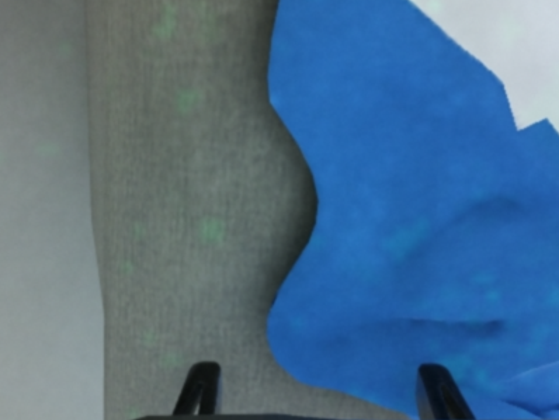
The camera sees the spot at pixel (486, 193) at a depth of 5.4 inches.
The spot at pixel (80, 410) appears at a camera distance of 23.2 inches.
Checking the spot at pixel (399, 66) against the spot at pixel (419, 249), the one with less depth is the spot at pixel (399, 66).
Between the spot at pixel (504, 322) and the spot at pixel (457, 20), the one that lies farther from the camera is the spot at pixel (504, 322).
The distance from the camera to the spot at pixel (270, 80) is 4.6 inches.
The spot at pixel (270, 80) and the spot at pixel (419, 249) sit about 2.0 inches from each other.
